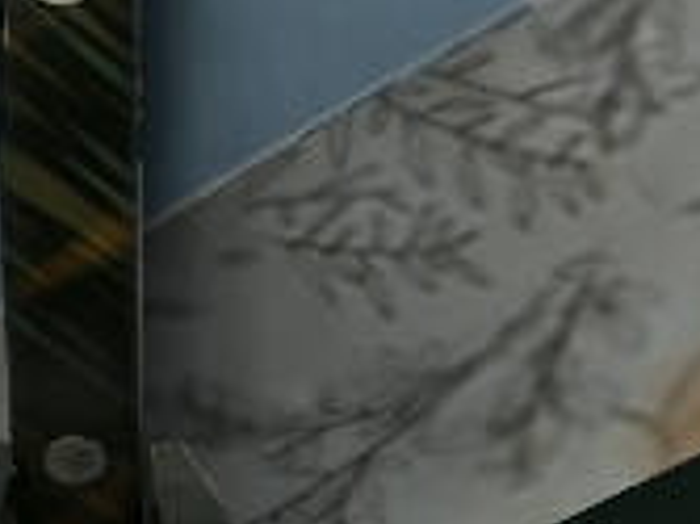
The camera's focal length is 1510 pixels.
Compare the spot at (x=94, y=144) with the dark handled utensil near (x=90, y=521): which one is closer to the camera?
Options: the dark handled utensil near (x=90, y=521) | the spot at (x=94, y=144)
Answer:
the spot at (x=94, y=144)
Compare the spot at (x=500, y=44) with the spot at (x=102, y=31): which one is closer to the camera?
Options: the spot at (x=500, y=44) | the spot at (x=102, y=31)
Answer:
the spot at (x=102, y=31)
I need to know if the spot at (x=127, y=345) is closer than 20 centimetres to the camera.
Options: Yes | No
Answer:
Yes
